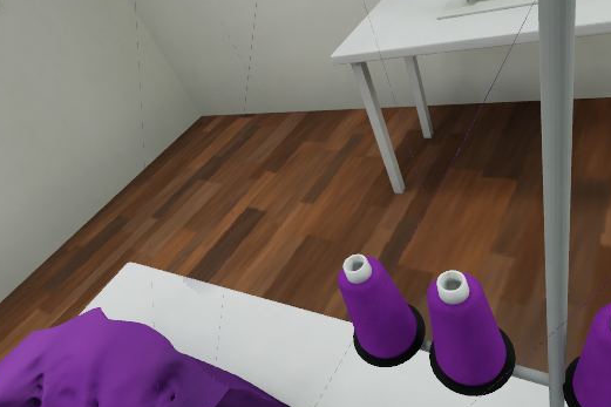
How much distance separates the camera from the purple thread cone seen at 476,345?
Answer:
It's 36.9 centimetres away.
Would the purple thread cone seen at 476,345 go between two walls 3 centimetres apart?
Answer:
No.
